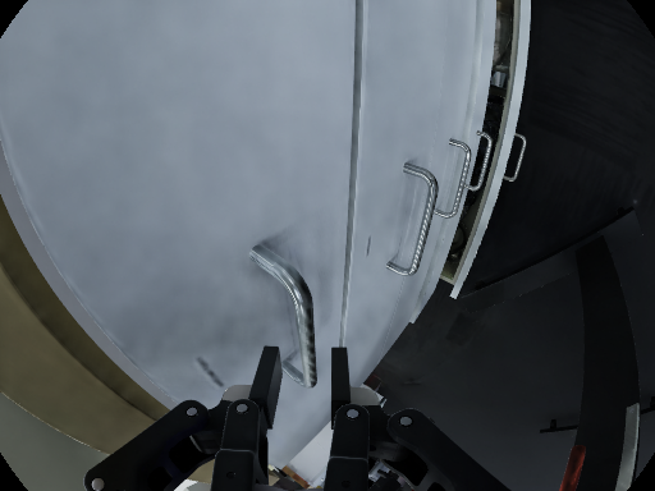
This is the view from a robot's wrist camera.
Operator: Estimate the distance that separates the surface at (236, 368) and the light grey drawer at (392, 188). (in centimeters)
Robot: 16.1 cm
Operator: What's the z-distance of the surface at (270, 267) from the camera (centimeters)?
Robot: 10.2 cm
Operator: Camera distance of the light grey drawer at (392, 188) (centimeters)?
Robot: 19.3 cm
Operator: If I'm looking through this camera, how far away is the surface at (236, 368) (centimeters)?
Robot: 13.3 cm
